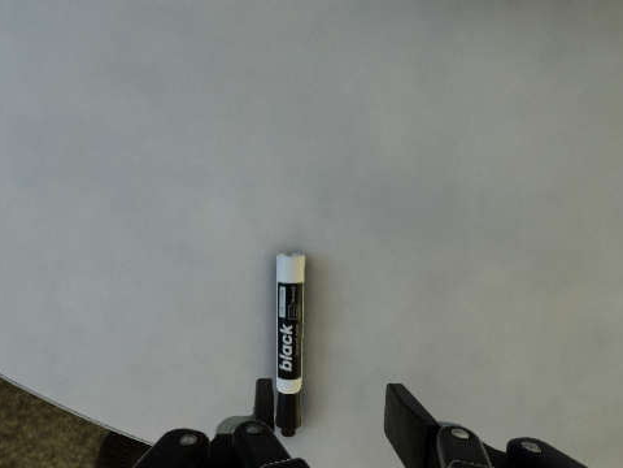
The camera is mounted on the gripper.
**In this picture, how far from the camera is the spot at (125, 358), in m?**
0.245 m or so.

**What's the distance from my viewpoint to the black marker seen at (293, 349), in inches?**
Approximately 9.7 in.

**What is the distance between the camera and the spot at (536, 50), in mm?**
Roughly 285 mm.

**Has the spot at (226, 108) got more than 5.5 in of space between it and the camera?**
yes

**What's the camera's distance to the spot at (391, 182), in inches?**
Depth: 10.7 in.

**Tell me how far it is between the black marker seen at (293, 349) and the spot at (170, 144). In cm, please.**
The distance is about 15.8 cm.

